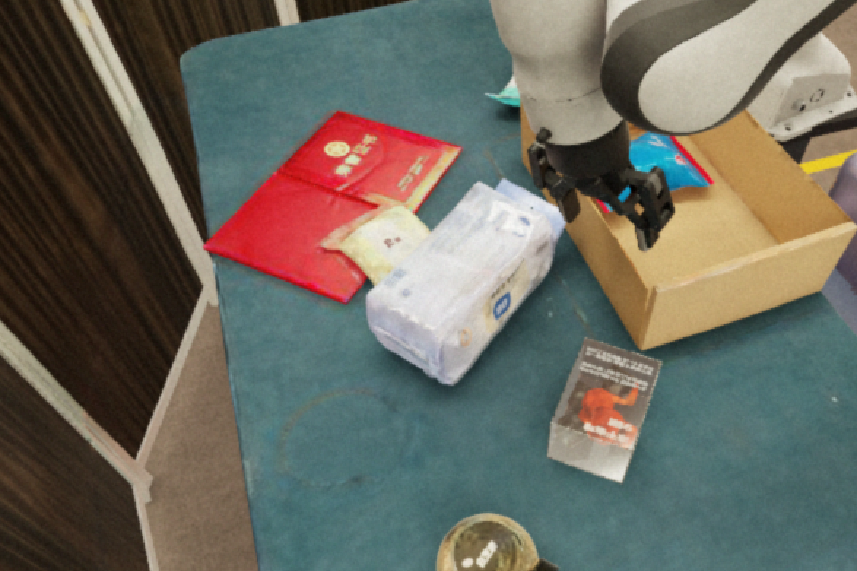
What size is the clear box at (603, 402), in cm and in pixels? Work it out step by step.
Actual size ~ 13.1 cm
Edges: (581, 469), (621, 349)
Apparent size = sqrt((621 - 581)**2 + (469 - 349)**2) = 126 px
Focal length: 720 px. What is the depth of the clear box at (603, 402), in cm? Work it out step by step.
Distance from the camera = focal length * actual size / apparent size = 720 * 13.1 / 126 = 74.9 cm
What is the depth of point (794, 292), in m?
0.857
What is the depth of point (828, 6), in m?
0.400
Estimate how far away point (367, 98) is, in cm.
112.4
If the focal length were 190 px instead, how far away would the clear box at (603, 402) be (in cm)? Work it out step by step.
Distance from the camera = focal length * actual size / apparent size = 190 * 13.1 / 126 = 19.8 cm
